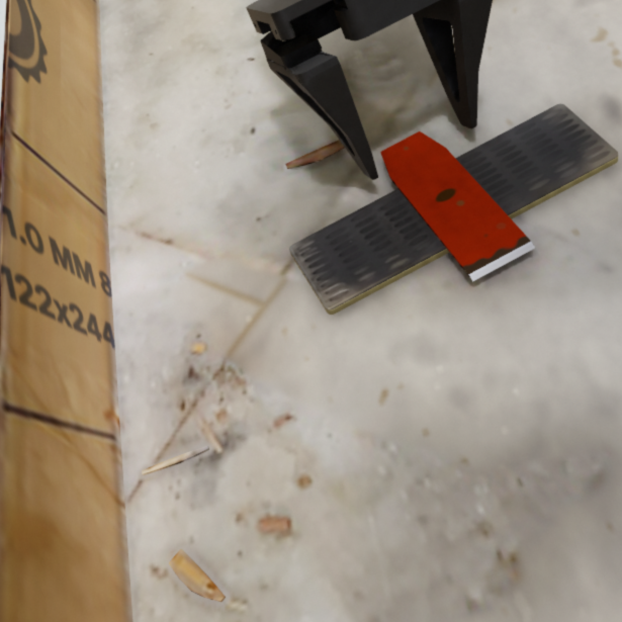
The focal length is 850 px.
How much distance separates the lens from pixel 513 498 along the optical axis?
1.129ft

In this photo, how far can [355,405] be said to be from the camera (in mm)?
387

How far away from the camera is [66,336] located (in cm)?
38.3

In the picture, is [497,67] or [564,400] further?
[497,67]

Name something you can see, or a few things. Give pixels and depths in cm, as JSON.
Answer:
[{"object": "orange plane iron", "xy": [468, 205], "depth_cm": 42.8}, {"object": "wood chip", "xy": [183, 564], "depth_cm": 36.0}, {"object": "sharpening stone", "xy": [366, 242], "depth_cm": 43.4}]

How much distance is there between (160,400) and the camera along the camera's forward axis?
41.6 cm

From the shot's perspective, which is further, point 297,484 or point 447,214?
point 447,214

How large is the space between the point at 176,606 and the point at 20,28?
0.317 meters

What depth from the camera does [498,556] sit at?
1.090ft

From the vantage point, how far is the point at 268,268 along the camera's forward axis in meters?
0.448

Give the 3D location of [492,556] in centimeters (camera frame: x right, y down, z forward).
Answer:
(7.0, 9.6, 33.3)

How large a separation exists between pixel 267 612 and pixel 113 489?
90 millimetres

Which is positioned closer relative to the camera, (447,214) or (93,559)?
(93,559)

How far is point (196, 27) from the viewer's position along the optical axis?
0.595 metres

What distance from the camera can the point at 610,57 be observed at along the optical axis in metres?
0.475

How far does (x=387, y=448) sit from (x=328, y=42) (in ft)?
0.958

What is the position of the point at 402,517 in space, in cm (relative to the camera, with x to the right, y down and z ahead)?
(3.7, 8.5, 35.1)

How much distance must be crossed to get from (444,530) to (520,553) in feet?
0.100
